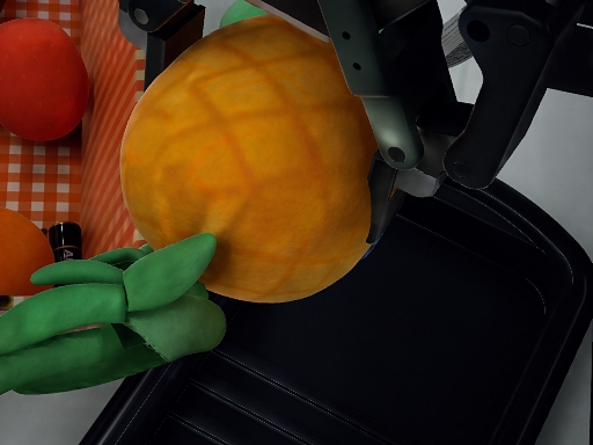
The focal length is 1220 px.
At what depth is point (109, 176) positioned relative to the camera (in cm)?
48.9

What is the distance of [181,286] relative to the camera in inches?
12.84

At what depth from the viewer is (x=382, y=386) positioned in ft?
1.72

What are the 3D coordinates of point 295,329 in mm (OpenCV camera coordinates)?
(0, 47, 535)

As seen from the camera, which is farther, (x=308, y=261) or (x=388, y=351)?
(x=388, y=351)

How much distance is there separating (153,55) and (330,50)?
0.05 m

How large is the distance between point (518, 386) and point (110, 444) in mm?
169

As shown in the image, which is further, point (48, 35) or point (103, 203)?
point (48, 35)

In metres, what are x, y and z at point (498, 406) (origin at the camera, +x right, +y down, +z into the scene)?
(0.087, 0.079, 0.524)

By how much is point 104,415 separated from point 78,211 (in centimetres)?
11.1

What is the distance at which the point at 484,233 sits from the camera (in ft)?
1.82

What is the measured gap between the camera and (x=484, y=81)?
29.7cm

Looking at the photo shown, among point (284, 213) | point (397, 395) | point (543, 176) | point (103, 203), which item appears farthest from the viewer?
point (543, 176)

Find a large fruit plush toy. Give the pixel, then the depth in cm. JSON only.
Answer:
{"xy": [217, 159], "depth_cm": 32.9}

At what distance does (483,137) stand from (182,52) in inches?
4.19

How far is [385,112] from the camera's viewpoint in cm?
32.2

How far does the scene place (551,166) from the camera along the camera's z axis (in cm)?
60.6

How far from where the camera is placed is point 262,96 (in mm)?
336
